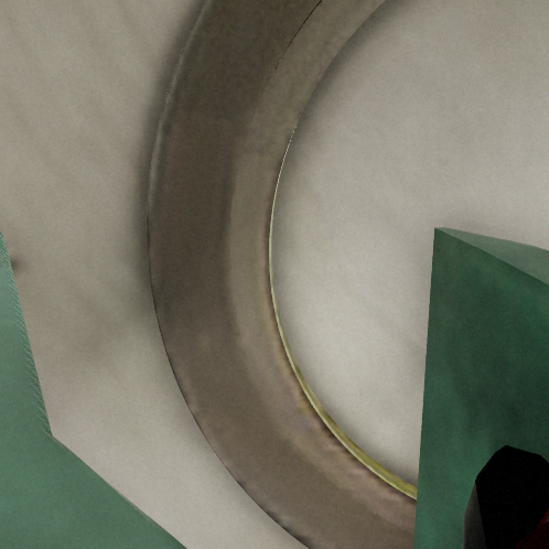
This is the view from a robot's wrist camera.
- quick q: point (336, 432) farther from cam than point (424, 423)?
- Yes.
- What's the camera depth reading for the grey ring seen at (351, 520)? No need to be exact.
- Around 4 inches.
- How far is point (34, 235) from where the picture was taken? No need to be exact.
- Around 4 inches.
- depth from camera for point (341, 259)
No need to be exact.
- Around 4 inches.
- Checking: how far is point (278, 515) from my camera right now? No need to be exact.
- Around 4 inches.
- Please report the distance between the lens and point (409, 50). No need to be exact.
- Around 4 inches.
